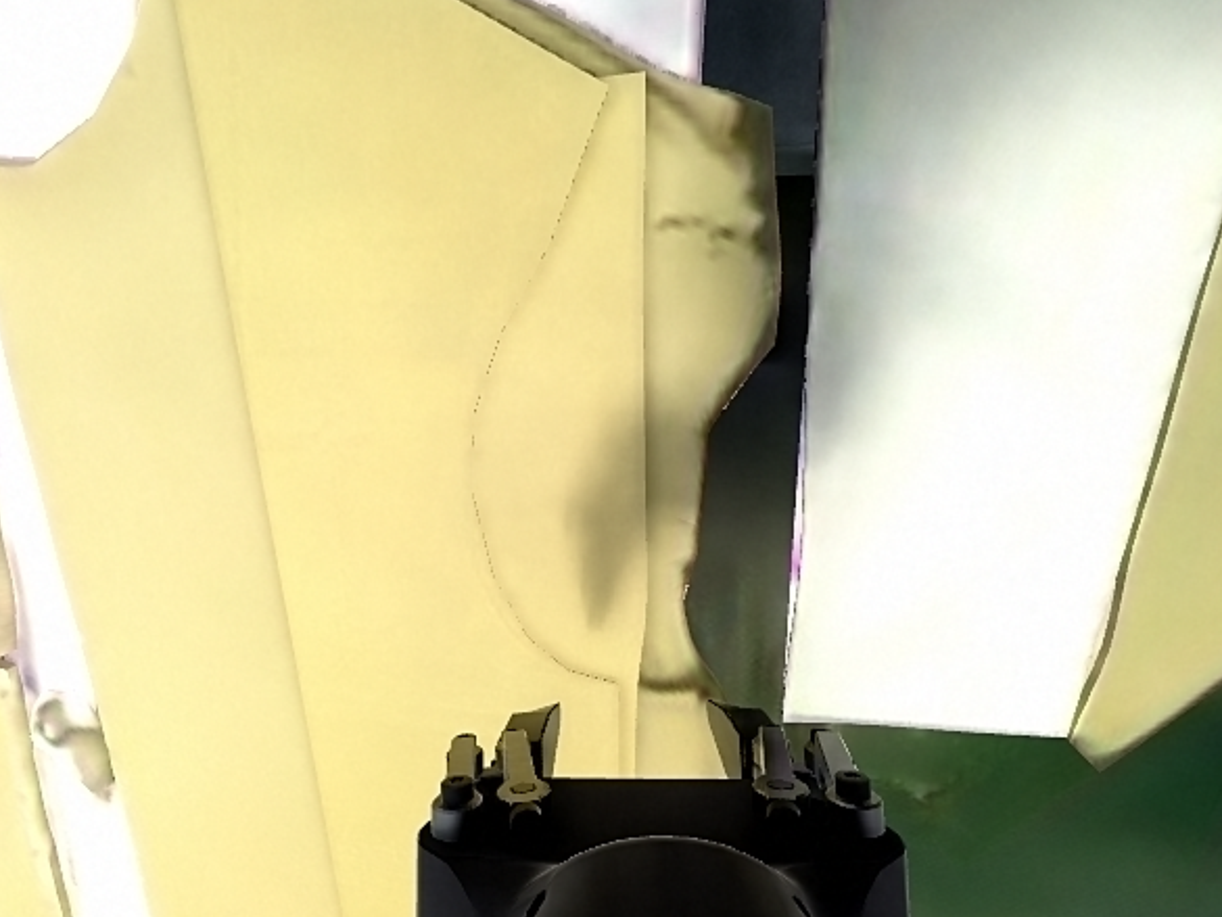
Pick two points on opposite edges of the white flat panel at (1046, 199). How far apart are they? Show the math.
True size ≈ 17.9 cm
Edges: (812, 174), (1221, 219)
Size in the image = √((1221 - 812)² + (219 - 174)²) = 411 px
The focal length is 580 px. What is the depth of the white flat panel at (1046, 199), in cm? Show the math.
Distance = focal length × true size / size in the image = 580 × 17.9 / 411 = 25.3 cm
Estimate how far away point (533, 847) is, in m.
0.107
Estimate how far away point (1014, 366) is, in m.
0.280
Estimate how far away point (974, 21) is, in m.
0.228
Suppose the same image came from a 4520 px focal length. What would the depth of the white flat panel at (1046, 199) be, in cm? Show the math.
Distance = focal length × true size / size in the image = 4520 × 17.9 / 411 = 196.9 cm
